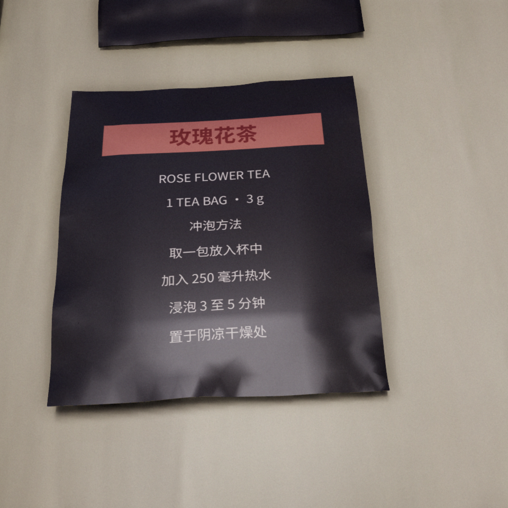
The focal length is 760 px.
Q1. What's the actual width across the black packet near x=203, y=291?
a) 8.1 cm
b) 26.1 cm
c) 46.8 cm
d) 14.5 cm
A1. a

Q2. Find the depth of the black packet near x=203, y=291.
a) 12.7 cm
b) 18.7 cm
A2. b

